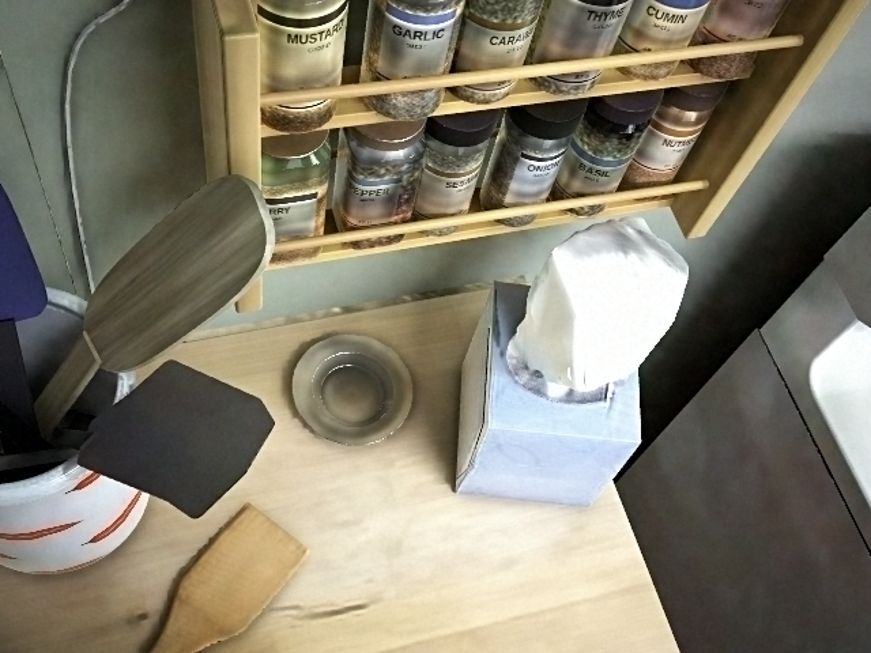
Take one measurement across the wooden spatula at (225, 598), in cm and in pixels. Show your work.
True span ≈ 6.0 cm
Edge pixels: (189, 567), (251, 621)
Apparent span = √((251 − 189)² + (621 − 567)²) = 82 px
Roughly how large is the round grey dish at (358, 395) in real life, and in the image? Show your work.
True span ≈ 9.6 cm
Edge pixels: (292, 390), (412, 390)
Apparent span = 412 − 292 = 120 px
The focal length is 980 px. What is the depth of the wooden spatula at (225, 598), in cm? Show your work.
Distance from the camera = focal length × true span / apparent span = 980 × 6.0 / 82 = 71.7 cm
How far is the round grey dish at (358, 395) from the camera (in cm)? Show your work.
Distance from the camera = focal length × true span / apparent span = 980 × 9.6 / 120 = 78.4 cm
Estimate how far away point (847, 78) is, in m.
0.747
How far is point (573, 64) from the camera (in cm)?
48.9
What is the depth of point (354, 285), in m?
0.809
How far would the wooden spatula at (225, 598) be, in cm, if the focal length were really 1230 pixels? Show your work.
Distance from the camera = focal length × true span / apparent span = 1230 × 6.0 / 82 = 90.0 cm
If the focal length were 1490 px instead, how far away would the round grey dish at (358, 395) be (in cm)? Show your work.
Distance from the camera = focal length × true span / apparent span = 1490 × 9.6 / 120 = 119.2 cm
